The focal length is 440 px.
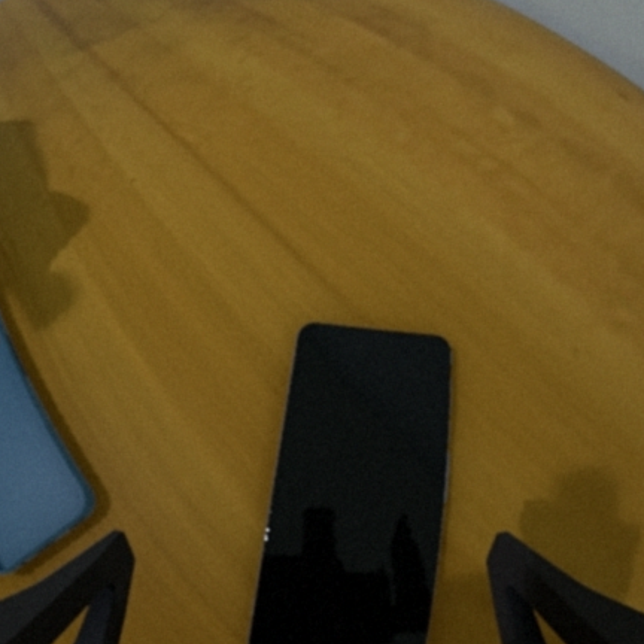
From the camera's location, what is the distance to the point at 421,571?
6.45 inches

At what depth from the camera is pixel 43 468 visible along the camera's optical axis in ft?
0.597

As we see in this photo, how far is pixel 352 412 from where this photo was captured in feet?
0.629

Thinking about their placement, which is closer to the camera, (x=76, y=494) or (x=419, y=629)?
(x=419, y=629)

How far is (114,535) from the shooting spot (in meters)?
0.097

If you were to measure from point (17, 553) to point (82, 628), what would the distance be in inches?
5.05

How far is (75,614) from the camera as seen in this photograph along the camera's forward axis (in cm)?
7.1

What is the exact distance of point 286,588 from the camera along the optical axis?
16.2 cm

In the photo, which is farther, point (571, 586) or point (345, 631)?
point (345, 631)

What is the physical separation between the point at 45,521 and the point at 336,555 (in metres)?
0.139

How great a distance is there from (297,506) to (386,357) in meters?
0.078

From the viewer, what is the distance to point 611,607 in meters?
0.061

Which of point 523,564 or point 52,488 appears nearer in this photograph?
point 523,564

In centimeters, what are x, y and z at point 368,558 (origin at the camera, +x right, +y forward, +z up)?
(2.0, 16.7, -10.0)

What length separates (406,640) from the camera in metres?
0.152

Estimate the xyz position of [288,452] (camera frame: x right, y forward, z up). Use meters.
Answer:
(-0.014, 0.185, -0.057)

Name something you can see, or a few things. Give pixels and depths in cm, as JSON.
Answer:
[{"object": "blue phone case", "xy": [11, 497], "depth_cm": 17.4}]

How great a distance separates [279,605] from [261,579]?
14mm
